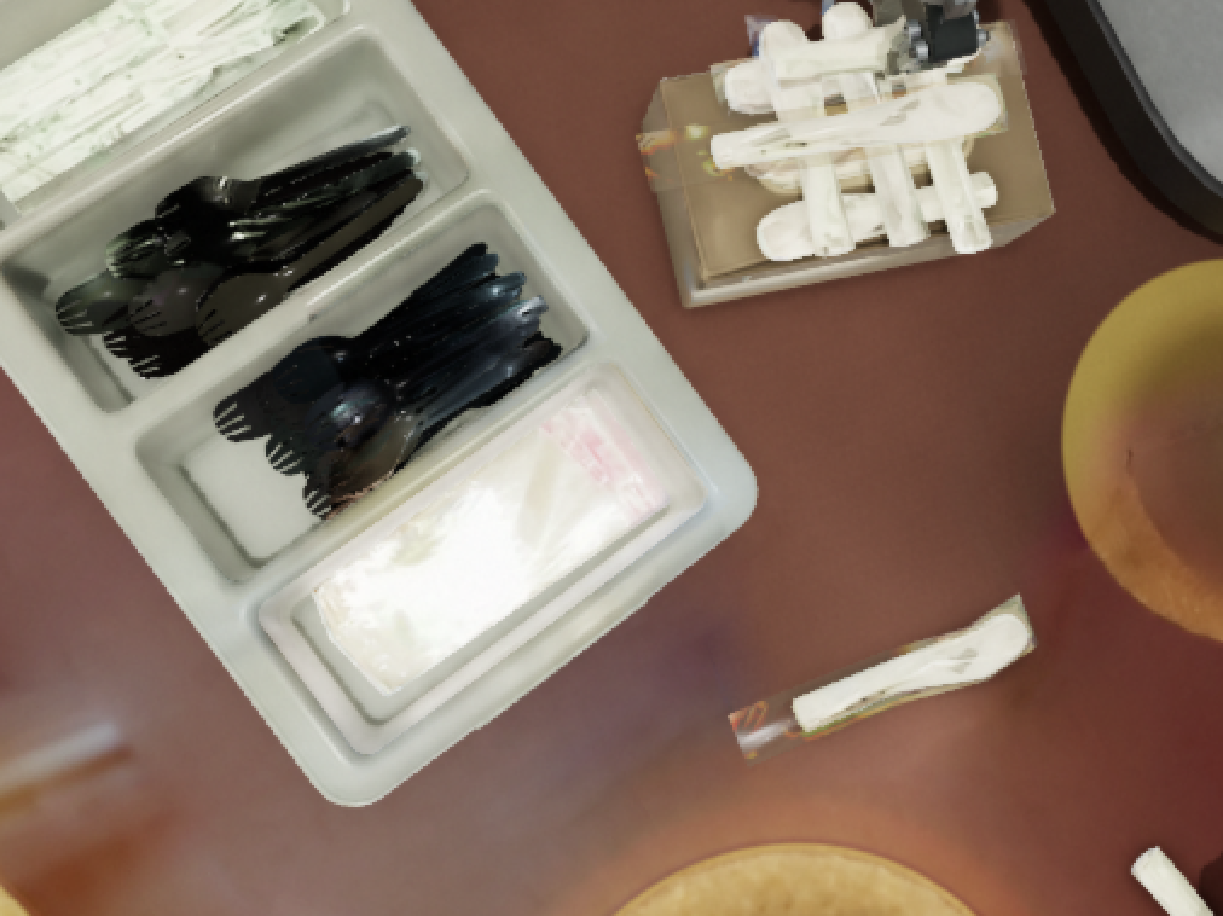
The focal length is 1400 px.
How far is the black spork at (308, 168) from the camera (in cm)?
84.2
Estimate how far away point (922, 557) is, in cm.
93.9
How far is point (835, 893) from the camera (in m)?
0.911
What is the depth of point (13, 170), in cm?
84.0
